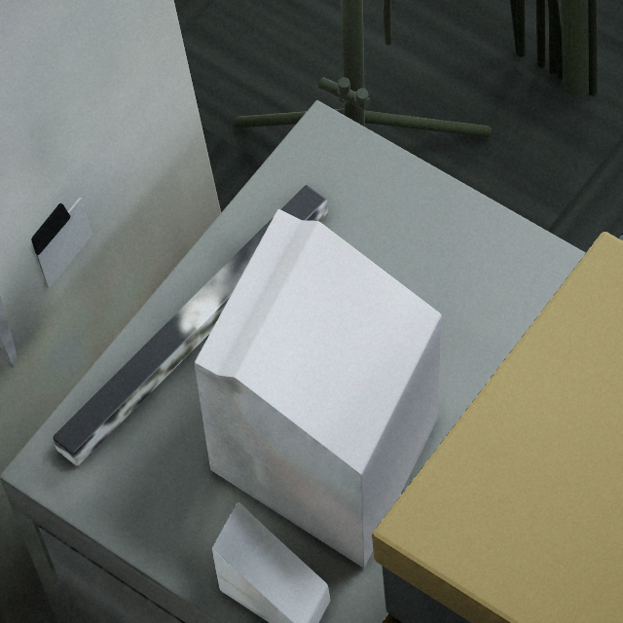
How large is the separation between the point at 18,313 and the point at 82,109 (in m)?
0.210

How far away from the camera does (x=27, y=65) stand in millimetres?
2029

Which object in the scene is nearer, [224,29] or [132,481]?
[132,481]

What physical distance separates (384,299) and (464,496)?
23.0 centimetres

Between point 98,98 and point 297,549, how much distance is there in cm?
43.1

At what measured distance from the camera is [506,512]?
1750mm

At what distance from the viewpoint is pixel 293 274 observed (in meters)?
1.925

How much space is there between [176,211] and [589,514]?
2.593 ft

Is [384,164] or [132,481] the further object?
[384,164]

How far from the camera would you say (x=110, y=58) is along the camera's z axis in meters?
2.146

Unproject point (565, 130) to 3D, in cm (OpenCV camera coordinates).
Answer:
(35.0, -24.9, 345.8)

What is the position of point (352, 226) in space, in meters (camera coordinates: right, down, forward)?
(0.036, -0.075, 2.202)

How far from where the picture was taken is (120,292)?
2410 mm

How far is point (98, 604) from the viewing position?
2229 millimetres

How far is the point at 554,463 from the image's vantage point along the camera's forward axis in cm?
176.6

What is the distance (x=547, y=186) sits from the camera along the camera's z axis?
341.9 cm

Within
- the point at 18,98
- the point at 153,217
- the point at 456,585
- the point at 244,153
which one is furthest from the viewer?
the point at 244,153
